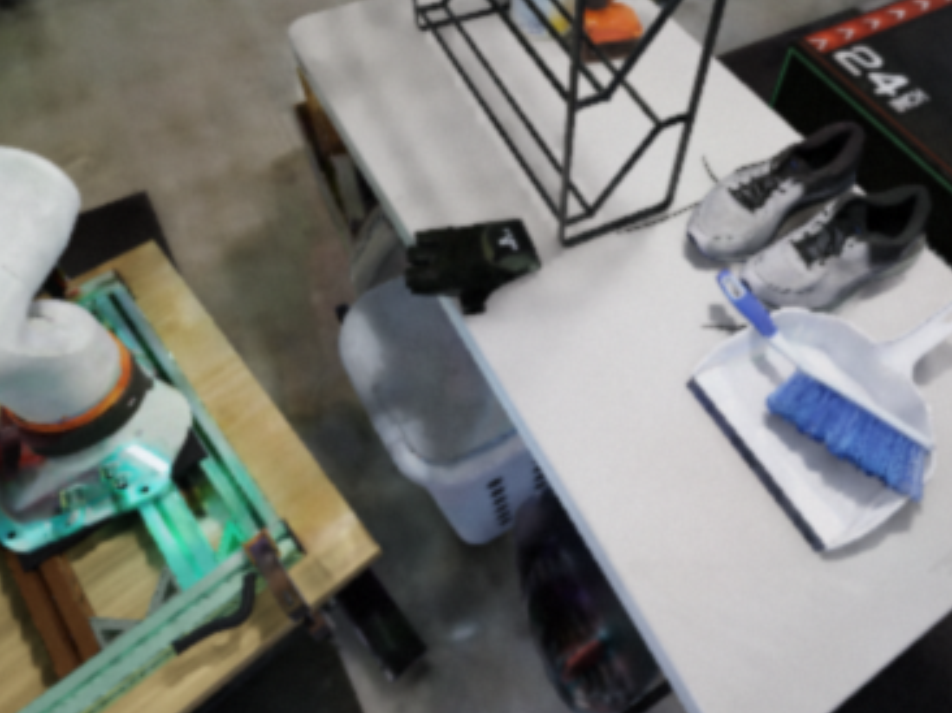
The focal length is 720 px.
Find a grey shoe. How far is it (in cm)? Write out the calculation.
Position in the image: (844, 230)
Opposite edges: (819, 213), (863, 284)
Span in pixels = √((863 − 819)² + (284 − 213)²) = 84 px
True span ≈ 10.4 cm
Distance from the camera = focal length × true span / span in pixels = 720 × 10.4 / 84 = 89.1 cm
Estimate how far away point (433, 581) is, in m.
1.515
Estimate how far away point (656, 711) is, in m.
1.399
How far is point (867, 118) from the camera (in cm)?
175.1
